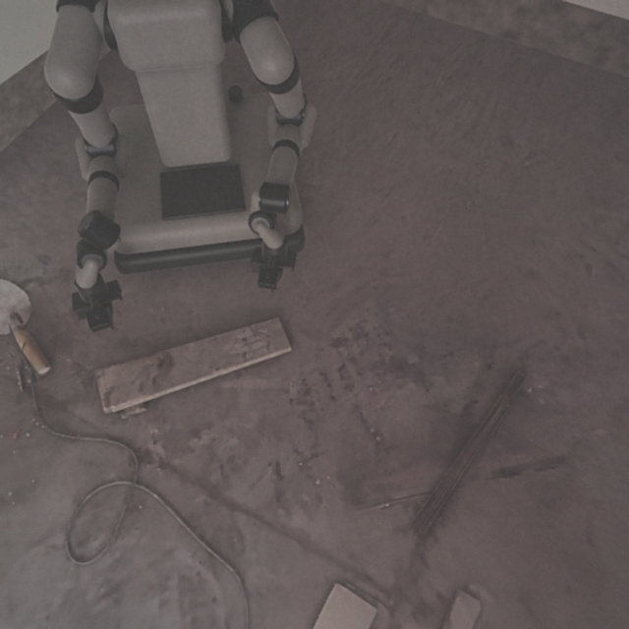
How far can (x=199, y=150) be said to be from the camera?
4.024 ft

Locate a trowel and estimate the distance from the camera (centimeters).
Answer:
(10, 297), 132.6 centimeters

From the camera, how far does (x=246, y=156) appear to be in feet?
4.394

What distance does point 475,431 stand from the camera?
3.919 feet

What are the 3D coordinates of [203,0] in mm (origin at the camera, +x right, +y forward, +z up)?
(-196, 915, 555)

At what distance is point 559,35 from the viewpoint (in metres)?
1.845

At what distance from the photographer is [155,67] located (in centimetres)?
99.4

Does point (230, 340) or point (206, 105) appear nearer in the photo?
point (206, 105)

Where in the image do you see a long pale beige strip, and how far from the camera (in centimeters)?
(465, 609), 101.6 centimeters

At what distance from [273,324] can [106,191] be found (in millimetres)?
488

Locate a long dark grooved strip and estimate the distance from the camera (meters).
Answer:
(485, 430), 1.186 meters

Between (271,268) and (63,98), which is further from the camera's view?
(271,268)

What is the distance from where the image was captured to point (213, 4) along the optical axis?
3.031 ft

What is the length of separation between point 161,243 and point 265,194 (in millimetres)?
318

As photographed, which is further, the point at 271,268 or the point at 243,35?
the point at 271,268

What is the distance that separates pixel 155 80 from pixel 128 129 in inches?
14.43

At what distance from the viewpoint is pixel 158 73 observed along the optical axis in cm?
103.5

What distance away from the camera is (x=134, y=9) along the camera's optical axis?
0.901 metres

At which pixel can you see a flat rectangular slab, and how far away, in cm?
[188,364], 123.2 cm

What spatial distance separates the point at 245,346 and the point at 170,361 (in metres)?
0.180

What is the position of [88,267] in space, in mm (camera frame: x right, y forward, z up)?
(-454, 1041, 94)
